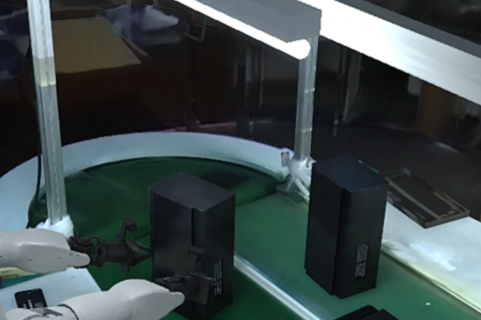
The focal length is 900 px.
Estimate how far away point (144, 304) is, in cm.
206.9
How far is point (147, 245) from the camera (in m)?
2.784
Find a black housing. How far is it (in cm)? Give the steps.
Position in the image: (330, 235)
Edge pixels: (341, 298), (351, 156)
Apparent size = sqrt((351 - 341)^2 + (298 - 156)^2) = 142 px
Real size ≈ 40.9 cm
Distance = focal length * real size / apparent size = 900 * 40.9 / 142 = 259.2 cm
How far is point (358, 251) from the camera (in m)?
2.543
